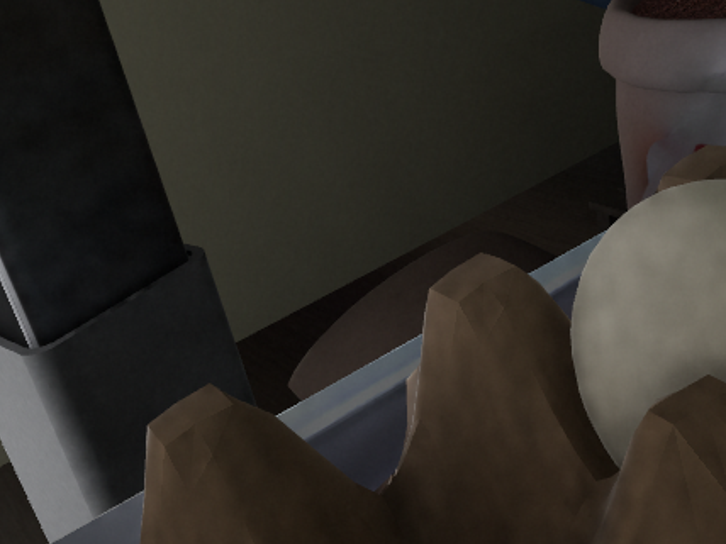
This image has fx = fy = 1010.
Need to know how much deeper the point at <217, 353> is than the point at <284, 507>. 53.9 cm
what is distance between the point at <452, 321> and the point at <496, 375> 1.0 cm
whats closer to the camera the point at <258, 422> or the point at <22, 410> the point at <258, 422>
